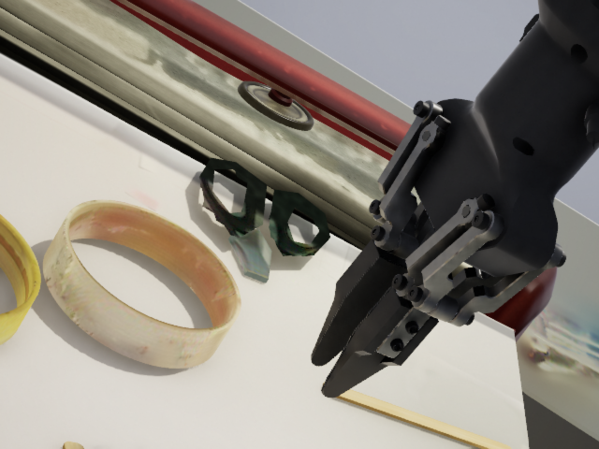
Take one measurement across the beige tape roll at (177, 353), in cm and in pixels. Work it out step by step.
Actual size ≈ 8.8 cm
Opposite edges: (56, 233), (225, 335)
Size in pixels = √((225 − 56)² + (335 − 233)²) = 197 px
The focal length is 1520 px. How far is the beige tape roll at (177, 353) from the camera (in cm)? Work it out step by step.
Depth = focal length × actual size / size in pixels = 1520 × 8.8 / 197 = 67.9 cm
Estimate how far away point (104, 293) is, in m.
0.655
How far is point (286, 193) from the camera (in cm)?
85.8
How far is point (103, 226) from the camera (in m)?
0.725
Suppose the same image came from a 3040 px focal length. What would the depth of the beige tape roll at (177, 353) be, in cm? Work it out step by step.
Depth = focal length × actual size / size in pixels = 3040 × 8.8 / 197 = 135.8 cm
